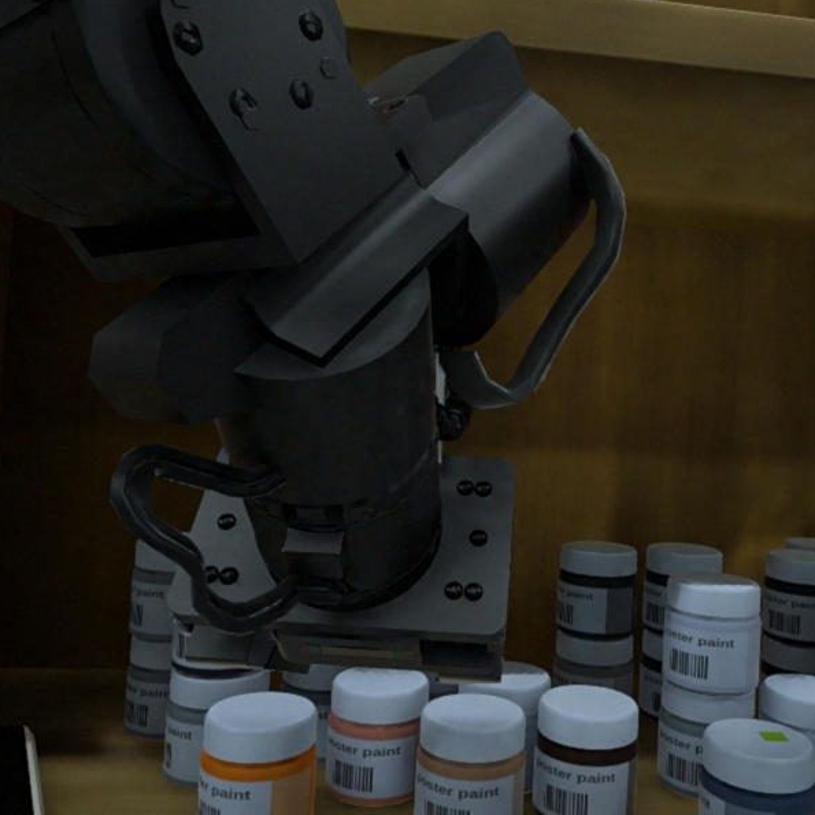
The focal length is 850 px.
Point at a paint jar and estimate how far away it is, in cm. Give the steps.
Pixel: (611, 610)
Edge pixels: (557, 603), (635, 608)
Apparent size = sqrt((635 - 557)^2 + (608 - 603)^2) = 78 px
Actual size ≈ 4.7 cm
Depth = focal length * actual size / apparent size = 850 * 4.7 / 78 = 51.2 cm
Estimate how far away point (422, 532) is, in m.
0.247
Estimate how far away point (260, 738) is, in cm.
34.5
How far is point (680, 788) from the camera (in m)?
0.419
